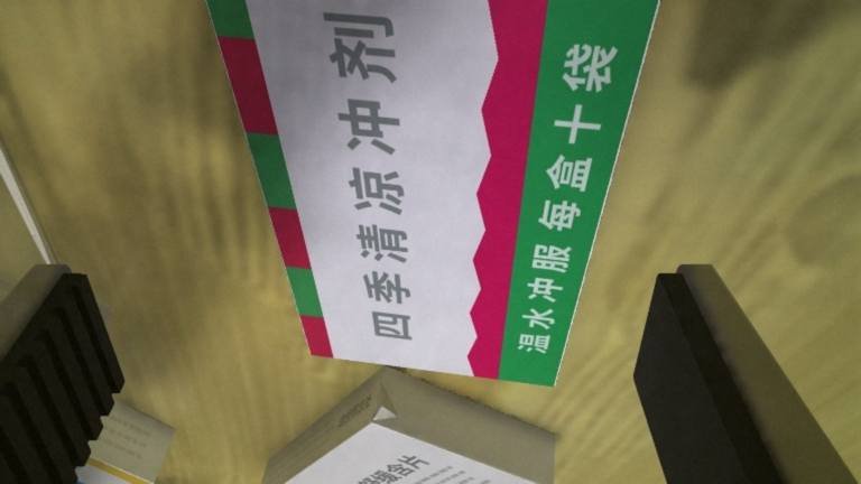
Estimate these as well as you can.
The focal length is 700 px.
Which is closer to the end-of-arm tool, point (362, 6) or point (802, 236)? Point (362, 6)
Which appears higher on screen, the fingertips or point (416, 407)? The fingertips
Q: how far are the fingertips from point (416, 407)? 14.2 cm
